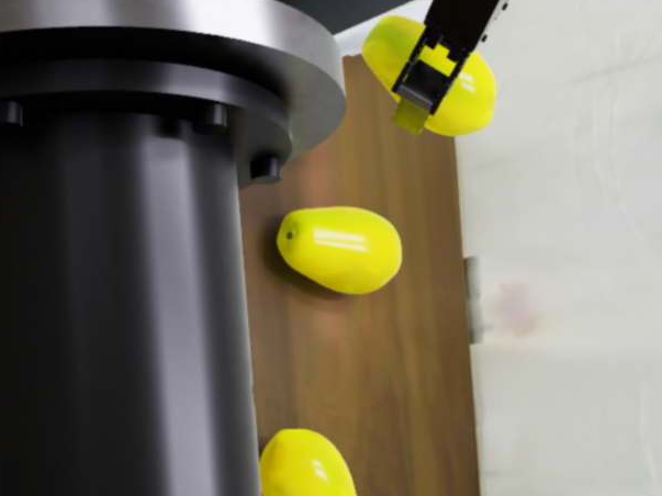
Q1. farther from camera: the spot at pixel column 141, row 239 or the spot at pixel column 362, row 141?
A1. Probably the spot at pixel column 362, row 141.

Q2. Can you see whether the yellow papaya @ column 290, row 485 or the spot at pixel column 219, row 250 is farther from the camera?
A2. The yellow papaya @ column 290, row 485, it's more distant.

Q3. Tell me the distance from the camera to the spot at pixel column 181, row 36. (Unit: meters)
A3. Maybe 0.46m.

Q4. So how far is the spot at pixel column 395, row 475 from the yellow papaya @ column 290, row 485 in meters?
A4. Roughly 0.18m in a straight line.

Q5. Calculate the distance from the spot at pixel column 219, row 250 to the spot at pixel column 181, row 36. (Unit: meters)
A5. I get 0.07m.

